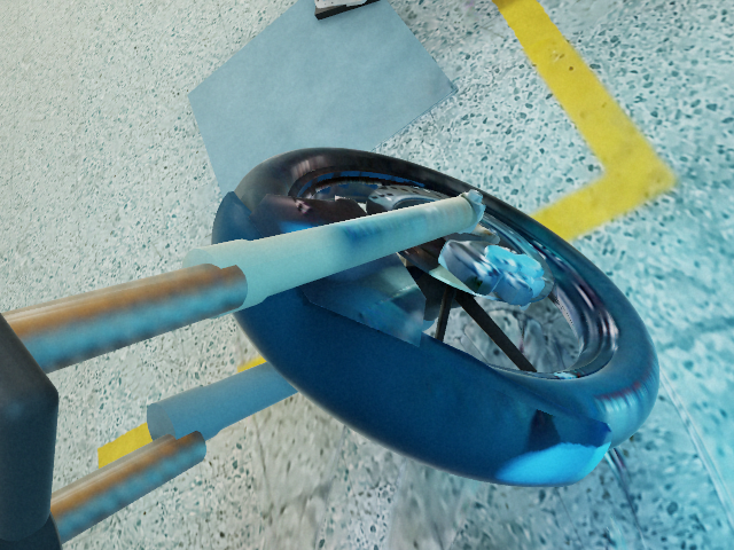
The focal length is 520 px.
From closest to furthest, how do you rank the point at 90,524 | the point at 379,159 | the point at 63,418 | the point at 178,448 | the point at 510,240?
the point at 90,524
the point at 178,448
the point at 510,240
the point at 379,159
the point at 63,418

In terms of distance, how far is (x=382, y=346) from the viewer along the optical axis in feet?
1.434

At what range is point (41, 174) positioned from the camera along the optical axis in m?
1.814

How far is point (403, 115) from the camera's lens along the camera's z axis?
3.820 ft

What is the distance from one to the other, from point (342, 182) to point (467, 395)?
0.447 m

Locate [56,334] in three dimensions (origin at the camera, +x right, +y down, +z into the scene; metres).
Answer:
(-0.153, 0.029, 0.255)

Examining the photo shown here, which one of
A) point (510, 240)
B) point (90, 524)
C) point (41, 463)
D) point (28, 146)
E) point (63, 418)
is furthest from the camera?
point (28, 146)

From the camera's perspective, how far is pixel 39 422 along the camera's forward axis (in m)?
0.213

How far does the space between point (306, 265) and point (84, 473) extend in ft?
3.820

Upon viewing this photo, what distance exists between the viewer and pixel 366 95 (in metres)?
1.235

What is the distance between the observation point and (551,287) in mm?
654

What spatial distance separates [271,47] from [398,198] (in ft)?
3.199

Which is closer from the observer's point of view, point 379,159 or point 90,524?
point 90,524

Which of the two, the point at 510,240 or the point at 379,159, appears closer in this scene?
the point at 510,240

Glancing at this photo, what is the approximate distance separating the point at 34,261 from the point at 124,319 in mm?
1656

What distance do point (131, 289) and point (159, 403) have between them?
191mm

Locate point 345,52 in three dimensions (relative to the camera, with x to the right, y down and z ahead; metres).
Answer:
(-0.054, -0.567, 1.317)

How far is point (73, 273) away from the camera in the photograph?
1.537 metres

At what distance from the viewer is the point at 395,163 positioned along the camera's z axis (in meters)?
0.865

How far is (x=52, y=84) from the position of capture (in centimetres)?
200.8

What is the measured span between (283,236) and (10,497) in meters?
0.236

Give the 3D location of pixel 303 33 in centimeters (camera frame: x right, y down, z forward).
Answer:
(-17.4, -66.0, 141.7)
